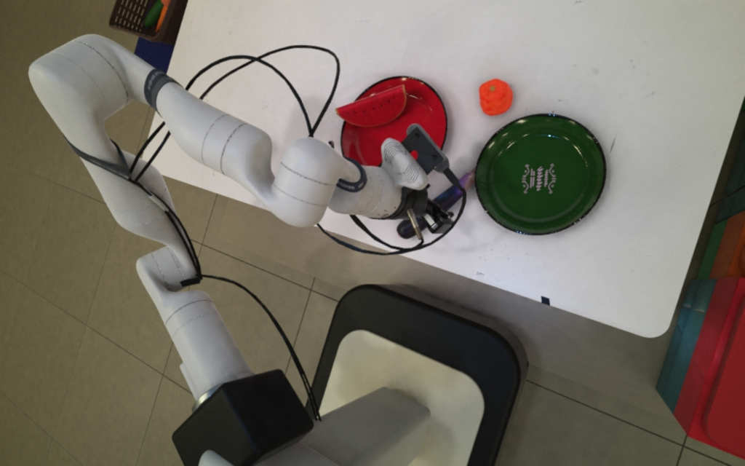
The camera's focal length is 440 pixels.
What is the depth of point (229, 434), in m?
0.661
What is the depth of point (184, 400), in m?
1.872
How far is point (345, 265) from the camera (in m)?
1.607
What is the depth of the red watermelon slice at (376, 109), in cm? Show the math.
Actual size ≈ 13.9 cm
Edge pixels: (346, 120), (406, 99)
Size in the image = sqrt((406 - 346)^2 + (120 - 99)^2) = 64 px
Distance from the camera = focal length * actual size / size in the image = 440 * 13.9 / 64 = 95.6 cm
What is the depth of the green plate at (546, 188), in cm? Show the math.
Actual size ≈ 22.5 cm
Edge pixels: (474, 174), (606, 174)
Size in the image = 606 - 474 = 132 px
Distance from the camera = focal length * actual size / size in the image = 440 * 22.5 / 132 = 75.0 cm
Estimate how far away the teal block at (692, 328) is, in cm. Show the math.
Actual size ≈ 30.0 cm
Edge pixels: (667, 407), (709, 278)
Size in the image = sqrt((709 - 667)^2 + (407 - 278)^2) = 136 px
Distance from the camera = focal length * actual size / size in the image = 440 * 30.0 / 136 = 97.1 cm
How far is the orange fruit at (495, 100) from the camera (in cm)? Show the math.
Actual size ≈ 6.9 cm
Edge pixels: (495, 78), (495, 115)
Size in the image = 115 - 78 = 37 px
Distance from the camera = focal length * actual size / size in the image = 440 * 6.9 / 37 = 82.1 cm
